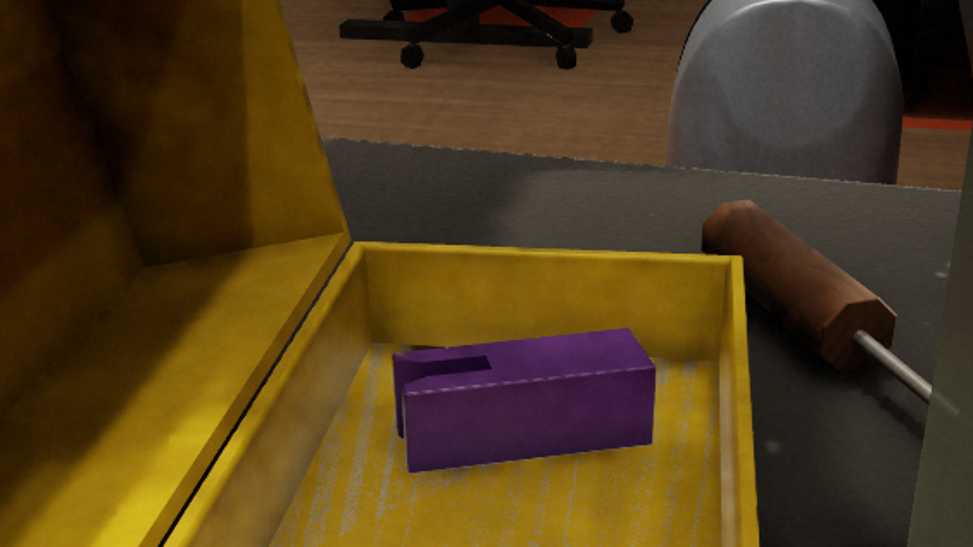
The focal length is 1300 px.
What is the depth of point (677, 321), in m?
0.24
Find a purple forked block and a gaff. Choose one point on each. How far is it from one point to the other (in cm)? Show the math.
Purple forked block: at (601, 389), depth ≈ 20.8 cm
Gaff: at (803, 306), depth ≈ 26.1 cm
Gap across the image ≈ 4.9 cm
Depth gap = 26.1 - 20.8 = 5.3 cm
Total distance = √(gap across the image² + depth gap²) = √(4.9² + 5.3²) = 7.2 cm
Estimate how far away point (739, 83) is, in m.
0.53
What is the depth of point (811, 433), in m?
0.24
